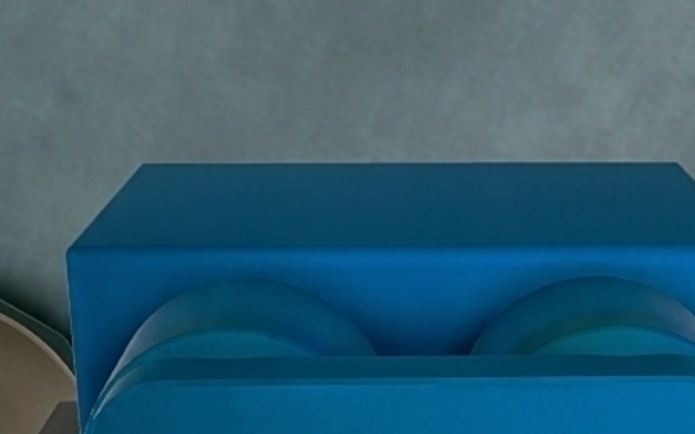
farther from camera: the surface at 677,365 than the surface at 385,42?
no
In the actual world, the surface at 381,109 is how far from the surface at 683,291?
They're about 194 millimeters apart.
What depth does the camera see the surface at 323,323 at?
Its depth is about 116 millimeters.
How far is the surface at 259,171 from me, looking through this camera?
Roughly 153 millimeters.
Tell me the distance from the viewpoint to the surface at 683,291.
121 millimeters, roughly.
